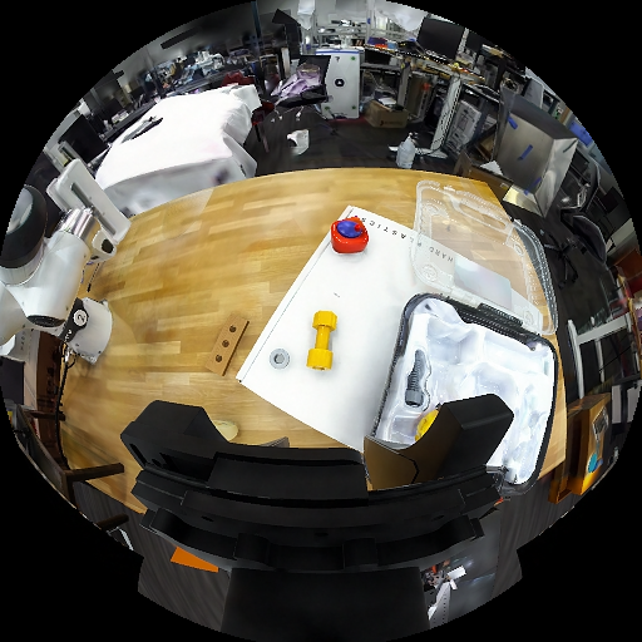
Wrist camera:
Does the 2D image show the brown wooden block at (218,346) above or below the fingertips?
In the 2D image, the brown wooden block at (218,346) is above the fingertips.
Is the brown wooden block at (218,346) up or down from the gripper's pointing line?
It's down in the gripper's frame.
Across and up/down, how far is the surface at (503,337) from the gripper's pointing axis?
Move 22.4 cm right and 3.7 cm up.
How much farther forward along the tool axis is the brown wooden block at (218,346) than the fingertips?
23.5 cm ahead.
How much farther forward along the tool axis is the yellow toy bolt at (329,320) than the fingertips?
13.6 cm ahead.
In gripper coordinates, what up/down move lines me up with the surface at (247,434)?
Shift 17.1 cm down.
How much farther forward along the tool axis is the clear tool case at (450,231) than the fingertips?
26.0 cm ahead.
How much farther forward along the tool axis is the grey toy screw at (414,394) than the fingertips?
5.3 cm ahead.
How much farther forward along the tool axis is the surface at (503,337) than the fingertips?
9.2 cm ahead.
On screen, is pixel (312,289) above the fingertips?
Yes.
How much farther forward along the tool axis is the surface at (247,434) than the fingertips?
14.6 cm ahead.
